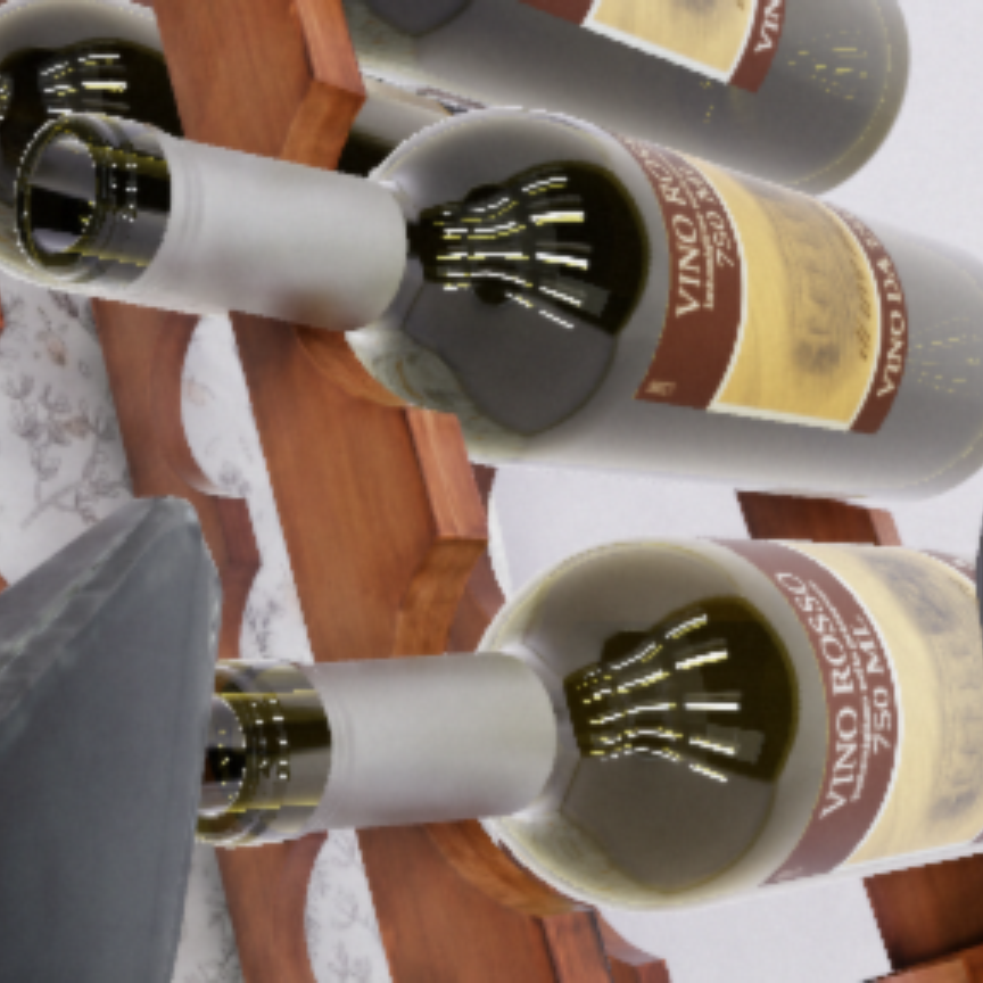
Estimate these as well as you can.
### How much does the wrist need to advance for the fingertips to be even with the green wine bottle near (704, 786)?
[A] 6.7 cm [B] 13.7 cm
[A] 6.7 cm

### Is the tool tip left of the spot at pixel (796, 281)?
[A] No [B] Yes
[B] Yes

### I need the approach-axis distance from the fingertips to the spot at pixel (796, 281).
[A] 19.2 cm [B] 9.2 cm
[A] 19.2 cm

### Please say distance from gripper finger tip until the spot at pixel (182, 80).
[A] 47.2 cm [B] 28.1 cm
[B] 28.1 cm

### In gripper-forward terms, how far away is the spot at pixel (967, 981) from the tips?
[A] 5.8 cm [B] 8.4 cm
[B] 8.4 cm

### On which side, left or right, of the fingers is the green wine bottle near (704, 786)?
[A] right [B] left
[A] right

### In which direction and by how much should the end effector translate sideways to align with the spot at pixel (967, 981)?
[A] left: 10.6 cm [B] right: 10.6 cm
[B] right: 10.6 cm

